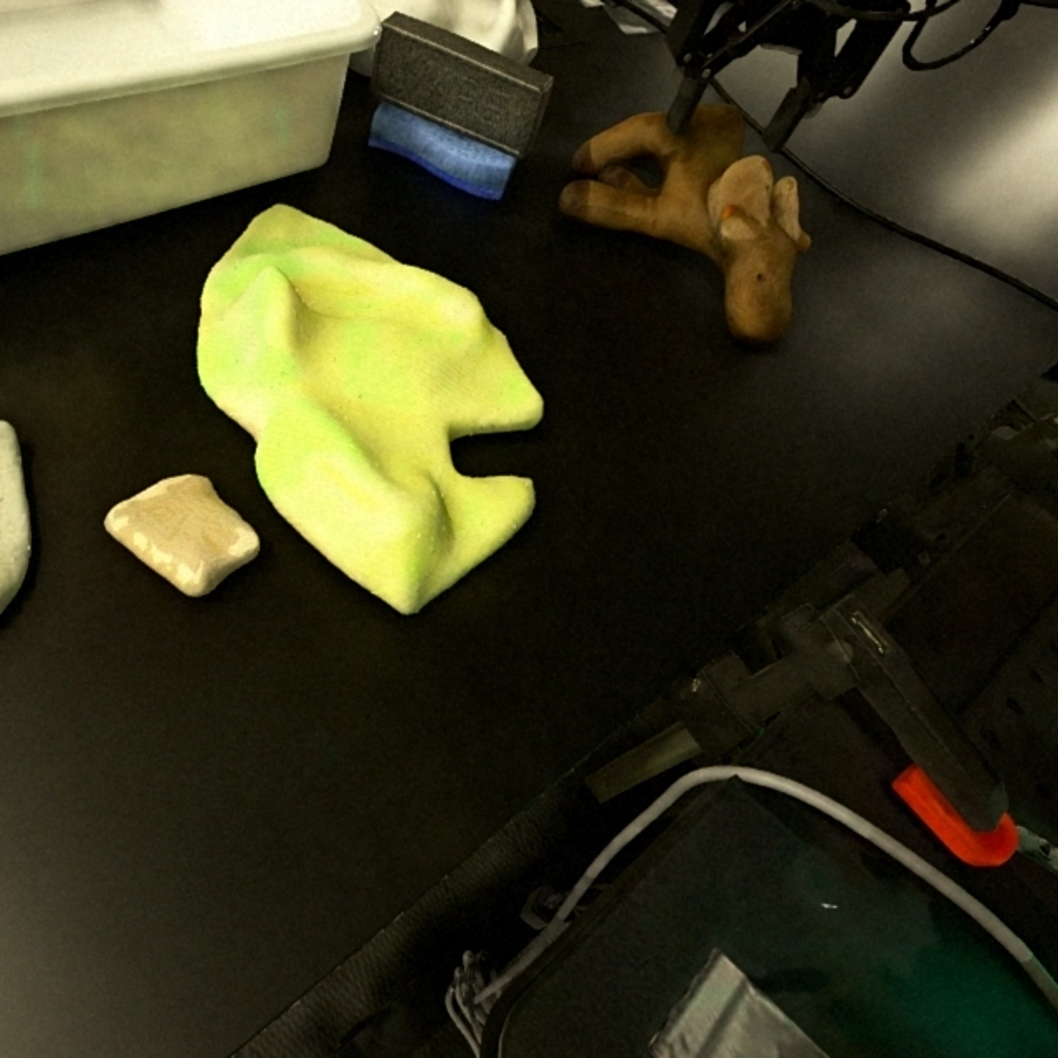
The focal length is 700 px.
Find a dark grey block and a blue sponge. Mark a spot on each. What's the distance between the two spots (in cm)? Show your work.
Dark grey block: pixel (420, 71), depth ≈ 50.1 cm
Blue sponge: pixel (447, 149), depth ≈ 51.8 cm
Offset in the image plane ≈ 5.0 cm
Depth offset = 51.8 - 50.1 = 1.7 cm
Straight-line distance = √(offset in the image plane² + depth offset²) = √(5.0² + 1.7²) = 5.3 cm
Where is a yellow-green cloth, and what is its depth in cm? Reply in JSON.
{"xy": [410, 379], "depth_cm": 37.3}
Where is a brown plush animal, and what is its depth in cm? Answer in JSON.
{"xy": [744, 240], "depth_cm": 47.9}
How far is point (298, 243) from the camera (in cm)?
44.7
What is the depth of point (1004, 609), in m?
0.352
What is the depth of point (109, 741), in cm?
27.4
